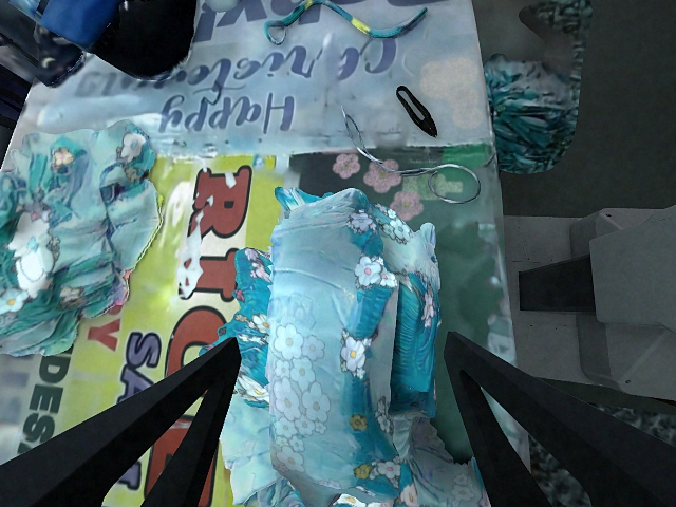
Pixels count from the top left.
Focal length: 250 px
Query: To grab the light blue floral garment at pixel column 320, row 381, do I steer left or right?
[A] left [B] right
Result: A
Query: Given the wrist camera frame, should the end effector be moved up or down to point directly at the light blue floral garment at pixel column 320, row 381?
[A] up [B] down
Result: B
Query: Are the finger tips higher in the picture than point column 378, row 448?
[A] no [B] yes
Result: B
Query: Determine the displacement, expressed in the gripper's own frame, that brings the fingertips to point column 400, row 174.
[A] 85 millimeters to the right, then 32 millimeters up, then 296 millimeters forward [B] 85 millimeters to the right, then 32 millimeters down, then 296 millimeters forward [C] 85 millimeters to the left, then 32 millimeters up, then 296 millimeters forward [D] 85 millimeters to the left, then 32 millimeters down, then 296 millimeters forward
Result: A
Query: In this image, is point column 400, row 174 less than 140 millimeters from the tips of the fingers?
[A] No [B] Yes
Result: A
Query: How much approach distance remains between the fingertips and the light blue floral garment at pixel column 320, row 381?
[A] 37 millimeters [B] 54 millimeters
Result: A
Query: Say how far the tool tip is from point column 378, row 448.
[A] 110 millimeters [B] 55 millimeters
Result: A
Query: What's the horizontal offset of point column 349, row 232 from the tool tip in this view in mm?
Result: 6 millimeters to the right
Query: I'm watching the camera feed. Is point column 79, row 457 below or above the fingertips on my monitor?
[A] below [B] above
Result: A
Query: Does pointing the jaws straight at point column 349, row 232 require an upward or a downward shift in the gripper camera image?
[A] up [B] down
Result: A
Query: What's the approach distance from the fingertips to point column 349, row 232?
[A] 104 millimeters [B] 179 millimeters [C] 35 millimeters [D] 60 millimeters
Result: A
